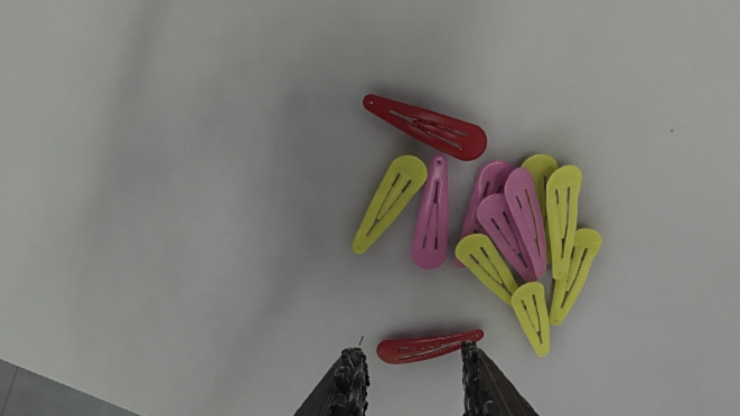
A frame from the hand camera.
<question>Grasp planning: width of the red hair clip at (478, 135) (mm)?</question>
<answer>I'd estimate 11 millimetres.</answer>
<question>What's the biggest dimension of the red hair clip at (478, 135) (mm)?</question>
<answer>42 millimetres or so.</answer>
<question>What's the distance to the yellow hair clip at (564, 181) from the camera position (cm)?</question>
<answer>It's roughly 12.2 centimetres from the lens.</answer>
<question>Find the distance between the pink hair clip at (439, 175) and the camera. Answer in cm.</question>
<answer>Its depth is about 12.7 centimetres.</answer>
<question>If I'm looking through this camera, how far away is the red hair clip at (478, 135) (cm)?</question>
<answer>Somewhere near 12.4 centimetres.</answer>
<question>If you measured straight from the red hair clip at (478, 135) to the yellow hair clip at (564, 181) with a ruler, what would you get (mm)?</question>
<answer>Approximately 32 millimetres.</answer>
